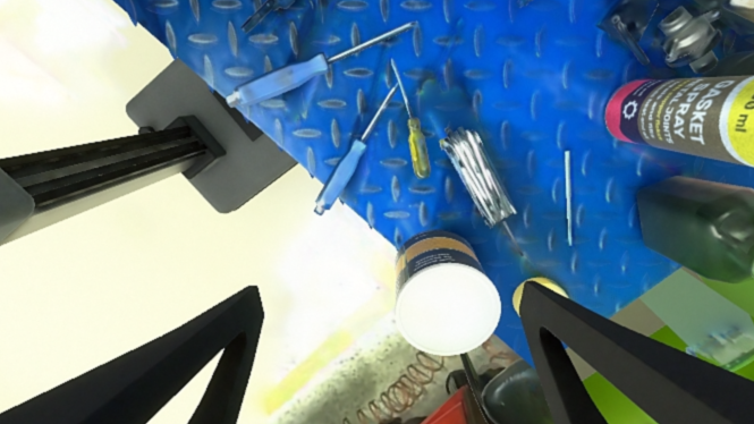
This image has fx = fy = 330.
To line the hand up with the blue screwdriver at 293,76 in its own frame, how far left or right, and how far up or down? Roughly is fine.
In the gripper frame, pointing the fingers straight at the blue screwdriver at 293,76 calls for a shift of 9 centimeters to the left and 4 centimeters up.
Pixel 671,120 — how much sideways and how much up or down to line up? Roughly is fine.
About 24 centimeters to the right and 2 centimeters up.
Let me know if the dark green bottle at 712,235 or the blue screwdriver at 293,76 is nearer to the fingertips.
closer: the blue screwdriver
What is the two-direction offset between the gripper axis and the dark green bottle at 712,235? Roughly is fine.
The alignment correction needed for the dark green bottle at 712,235 in gripper coordinates is 30 centimeters to the right and 8 centimeters down.
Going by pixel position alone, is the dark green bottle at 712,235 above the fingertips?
Yes.
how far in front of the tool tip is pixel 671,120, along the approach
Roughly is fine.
Approximately 19 centimeters.
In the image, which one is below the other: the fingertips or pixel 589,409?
In the image, pixel 589,409 is below the fingertips.
